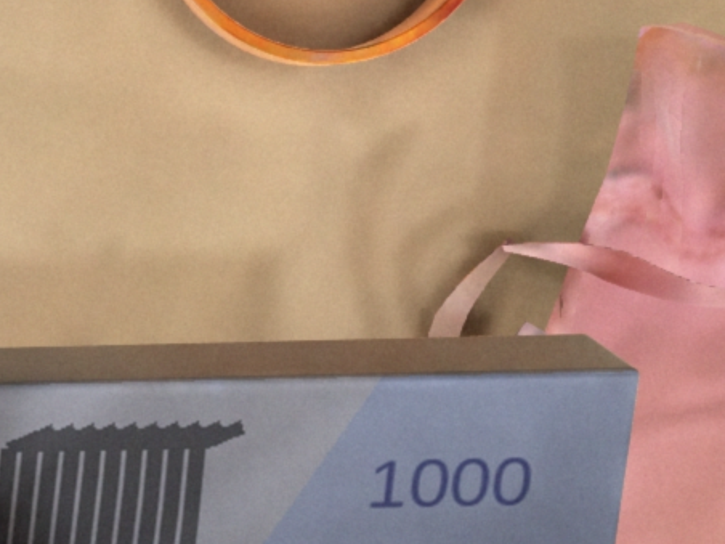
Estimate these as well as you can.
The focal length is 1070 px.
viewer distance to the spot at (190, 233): 19.0 cm
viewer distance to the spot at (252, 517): 9.4 cm
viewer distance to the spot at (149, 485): 9.2 cm
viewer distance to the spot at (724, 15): 19.9 cm
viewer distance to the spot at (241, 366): 9.5 cm
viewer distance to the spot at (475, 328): 20.2 cm
